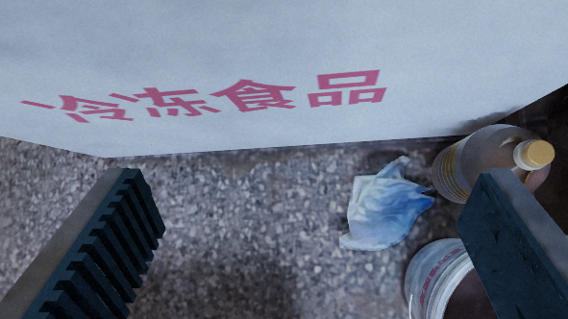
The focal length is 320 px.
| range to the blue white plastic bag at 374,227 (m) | 0.81 |
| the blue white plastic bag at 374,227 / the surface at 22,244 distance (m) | 1.06 |
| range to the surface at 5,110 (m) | 0.52 |
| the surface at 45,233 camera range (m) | 1.01 |
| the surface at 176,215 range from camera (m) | 0.94 |
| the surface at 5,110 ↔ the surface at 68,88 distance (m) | 0.17 |
